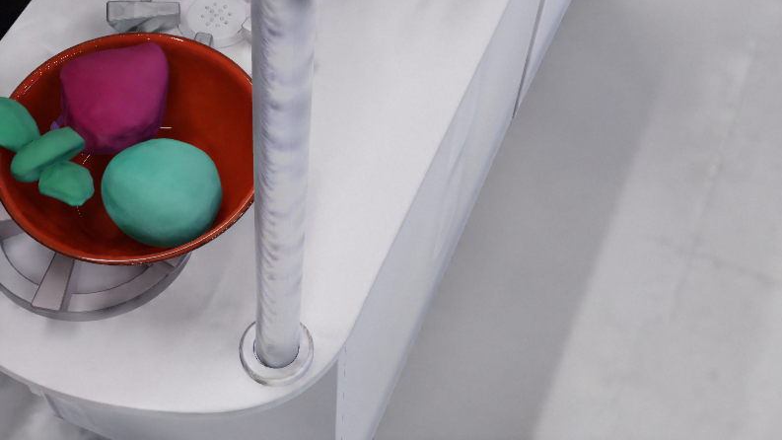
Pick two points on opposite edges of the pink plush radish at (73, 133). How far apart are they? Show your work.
Actual span: about 10.0 cm
Opposite edges: (10, 166), (168, 86)
Span in the image = sqrt((168 - 10)^2 + (166 - 86)^2) = 177 px
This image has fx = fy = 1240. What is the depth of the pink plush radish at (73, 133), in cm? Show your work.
Depth = focal length * actual span / span in the image = 1240 * 10.0 / 177 = 70.1 cm
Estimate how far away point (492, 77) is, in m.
1.044
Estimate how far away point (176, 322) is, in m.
0.747
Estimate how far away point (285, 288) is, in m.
0.649
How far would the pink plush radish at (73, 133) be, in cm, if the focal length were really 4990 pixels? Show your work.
Depth = focal length * actual span / span in the image = 4990 * 10.0 / 177 = 281.9 cm
